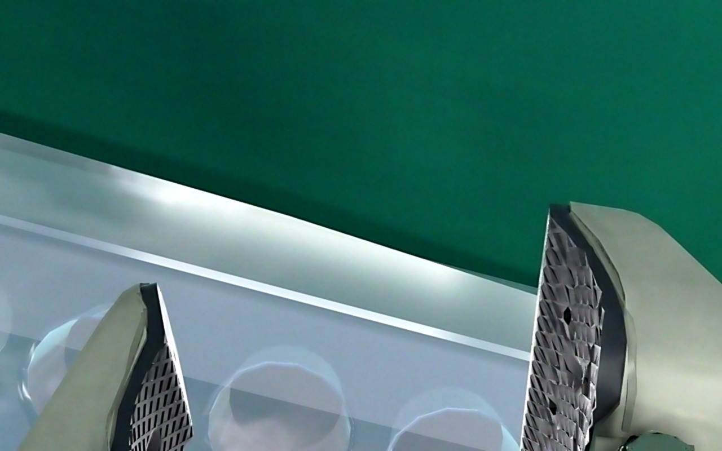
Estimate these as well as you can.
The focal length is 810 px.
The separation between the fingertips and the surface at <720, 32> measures 10 centimetres.
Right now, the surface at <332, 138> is 6 centimetres from the gripper tips.
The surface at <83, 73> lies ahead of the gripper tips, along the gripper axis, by 6 centimetres.
